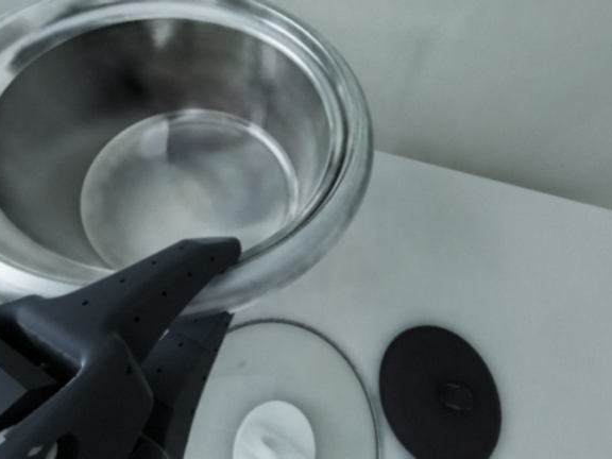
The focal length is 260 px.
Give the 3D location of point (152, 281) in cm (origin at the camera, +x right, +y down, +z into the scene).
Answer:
(-4.1, 1.4, 6.5)

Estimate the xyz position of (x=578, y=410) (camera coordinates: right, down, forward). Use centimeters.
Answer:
(27.9, 18.9, 31.1)

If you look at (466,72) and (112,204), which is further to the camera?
(466,72)

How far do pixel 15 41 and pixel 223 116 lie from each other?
143mm

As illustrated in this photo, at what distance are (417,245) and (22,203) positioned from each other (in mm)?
356

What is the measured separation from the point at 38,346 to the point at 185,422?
49 mm

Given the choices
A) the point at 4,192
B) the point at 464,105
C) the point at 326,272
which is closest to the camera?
the point at 4,192

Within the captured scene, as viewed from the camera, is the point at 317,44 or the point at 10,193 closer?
the point at 10,193

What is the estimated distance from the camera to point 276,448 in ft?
0.640

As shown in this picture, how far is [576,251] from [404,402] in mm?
338

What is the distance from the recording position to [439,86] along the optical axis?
341 mm

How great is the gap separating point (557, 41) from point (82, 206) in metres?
0.459

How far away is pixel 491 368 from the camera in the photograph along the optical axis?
0.993 ft

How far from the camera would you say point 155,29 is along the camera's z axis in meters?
0.177

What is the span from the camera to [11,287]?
0.080 meters

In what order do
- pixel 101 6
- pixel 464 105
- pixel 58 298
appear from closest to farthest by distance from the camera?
1. pixel 58 298
2. pixel 101 6
3. pixel 464 105

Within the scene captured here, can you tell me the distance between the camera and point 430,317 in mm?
306

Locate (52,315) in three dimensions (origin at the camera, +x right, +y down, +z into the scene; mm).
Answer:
(-56, 19, 52)

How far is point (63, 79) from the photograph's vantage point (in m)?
0.156

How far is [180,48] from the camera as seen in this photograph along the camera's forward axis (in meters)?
0.193

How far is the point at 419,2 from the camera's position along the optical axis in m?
0.265

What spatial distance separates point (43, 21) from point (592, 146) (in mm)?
600

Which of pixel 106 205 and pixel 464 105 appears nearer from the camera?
pixel 106 205
